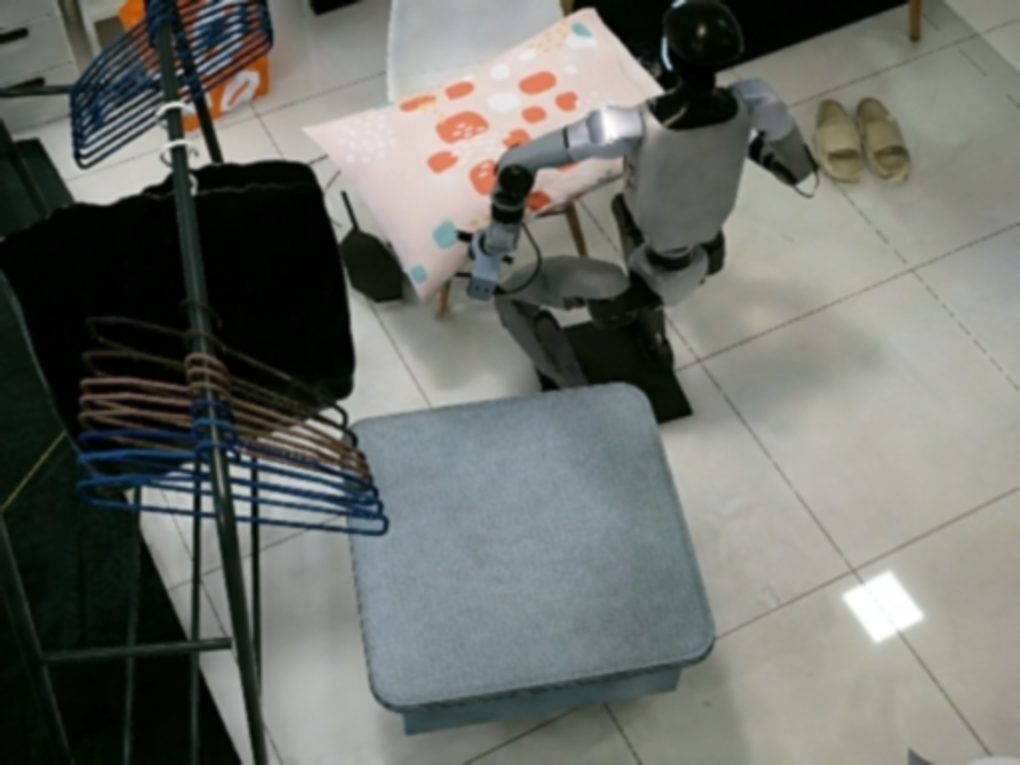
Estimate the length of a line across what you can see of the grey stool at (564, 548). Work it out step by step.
Physical size ≈ 60.2 cm
Edge pixels: (354, 581), (688, 530)
Size in pixels = √((688 - 354)² + (581 - 530)²) = 338 px
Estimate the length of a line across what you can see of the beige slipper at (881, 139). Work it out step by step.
Physical size ≈ 10.2 cm
Edge pixels: (864, 146), (902, 132)
Size in pixels = √((902 - 864)² + (146 - 132)²) = 40 px
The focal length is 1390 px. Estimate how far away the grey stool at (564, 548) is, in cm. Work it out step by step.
Depth = focal length × physical size / size in pixels = 1390 × 60.2 / 338 = 247.6 cm
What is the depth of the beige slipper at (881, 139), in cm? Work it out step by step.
Depth = focal length × physical size / size in pixels = 1390 × 10.2 / 40 = 354.4 cm
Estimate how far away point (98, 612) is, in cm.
279.9
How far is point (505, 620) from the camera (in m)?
2.388
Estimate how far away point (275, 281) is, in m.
2.066
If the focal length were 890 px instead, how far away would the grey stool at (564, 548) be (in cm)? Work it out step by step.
Depth = focal length × physical size / size in pixels = 890 × 60.2 / 338 = 158.5 cm
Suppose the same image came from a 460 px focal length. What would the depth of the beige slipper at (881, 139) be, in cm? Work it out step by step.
Depth = focal length × physical size / size in pixels = 460 × 10.2 / 40 = 117.3 cm
